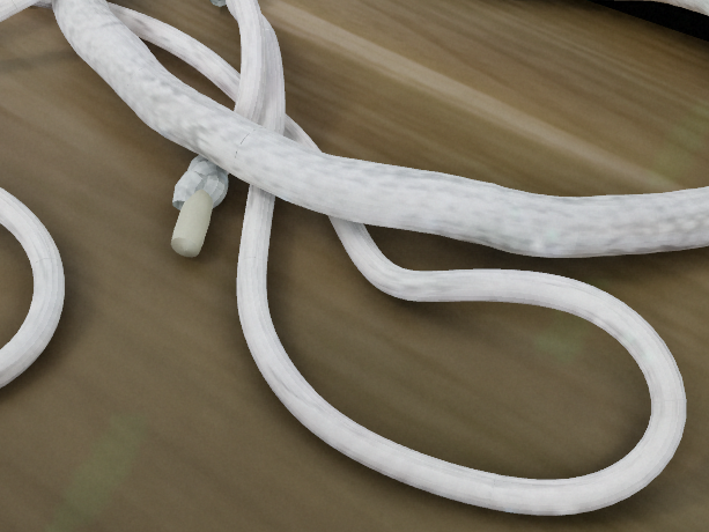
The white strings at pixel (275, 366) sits 0.248m from the camera.
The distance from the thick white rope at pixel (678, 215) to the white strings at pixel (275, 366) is 0.093m.
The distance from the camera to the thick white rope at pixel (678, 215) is 0.278m.
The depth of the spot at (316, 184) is 0.272m.
